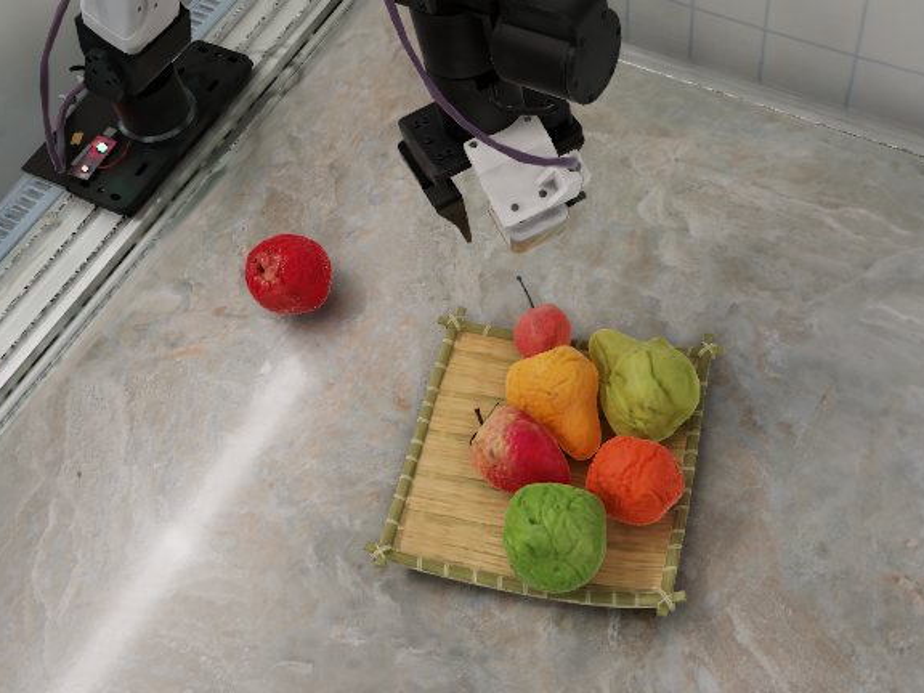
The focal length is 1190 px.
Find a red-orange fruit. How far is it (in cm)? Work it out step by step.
Position in the image: (615, 477)
Endpoints: (601, 446), (667, 511)
Size in the image = √((667 − 601)² + (511 − 446)²) = 93 px
Physical size ≈ 6.3 cm
Distance = focal length × physical size / size in the image = 1190 × 6.3 / 93 = 80.6 cm
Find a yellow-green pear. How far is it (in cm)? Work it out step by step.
Position in the image: (645, 384)
Endpoints: (638, 341), (661, 439)
Size in the image = √((661 − 638)² + (439 − 341)²) = 101 px
Physical size ≈ 7.2 cm
Distance = focal length × physical size / size in the image = 1190 × 7.2 / 101 = 84.8 cm
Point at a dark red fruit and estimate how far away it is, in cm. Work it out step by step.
Position in the image: (291, 265)
Endpoints: (247, 282), (331, 265)
Size in the image = √((331 − 247)² + (282 − 265)²) = 86 px
Physical size ≈ 6.8 cm
Distance = focal length × physical size / size in the image = 1190 × 6.8 / 86 = 94.1 cm
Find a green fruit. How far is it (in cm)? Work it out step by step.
Position in the image: (549, 533)
Endpoints: (554, 483), (554, 593)
Size in the image = 593 − 483 = 110 px
Physical size ≈ 7.2 cm
Distance = focal length × physical size / size in the image = 1190 × 7.2 / 110 = 77.9 cm
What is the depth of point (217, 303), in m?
0.988
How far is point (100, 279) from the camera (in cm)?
102.4
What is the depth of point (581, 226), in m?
1.001
